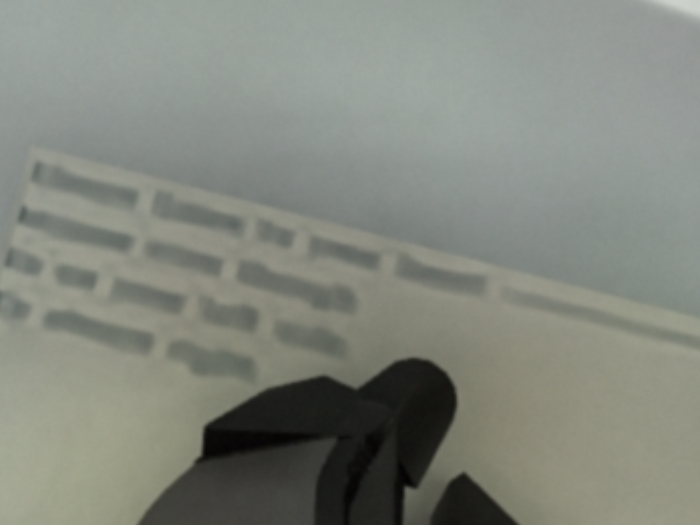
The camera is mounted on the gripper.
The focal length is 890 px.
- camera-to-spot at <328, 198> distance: 13.6 cm
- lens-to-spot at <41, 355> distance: 13.0 cm
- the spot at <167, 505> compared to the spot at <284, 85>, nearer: The spot at <167, 505>
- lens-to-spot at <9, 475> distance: 12.7 cm
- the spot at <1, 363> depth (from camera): 13.0 cm
